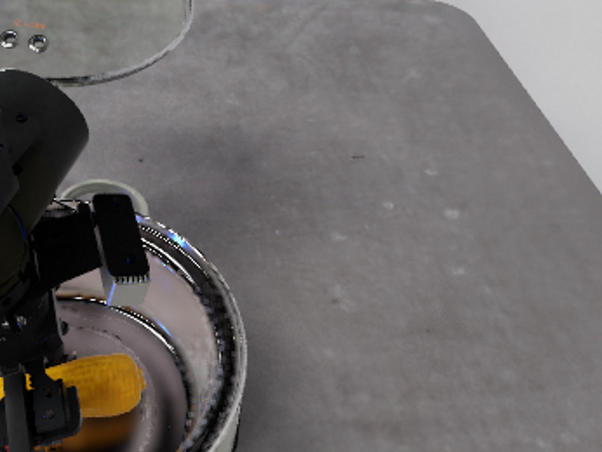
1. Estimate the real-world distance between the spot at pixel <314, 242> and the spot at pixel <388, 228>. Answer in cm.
8.6
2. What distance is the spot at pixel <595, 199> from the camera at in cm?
84.3
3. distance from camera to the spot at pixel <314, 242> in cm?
70.6
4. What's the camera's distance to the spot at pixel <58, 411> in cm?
37.0
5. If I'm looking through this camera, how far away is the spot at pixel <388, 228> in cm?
74.1
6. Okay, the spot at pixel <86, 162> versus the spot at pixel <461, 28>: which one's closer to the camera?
spot at pixel <86, 162>
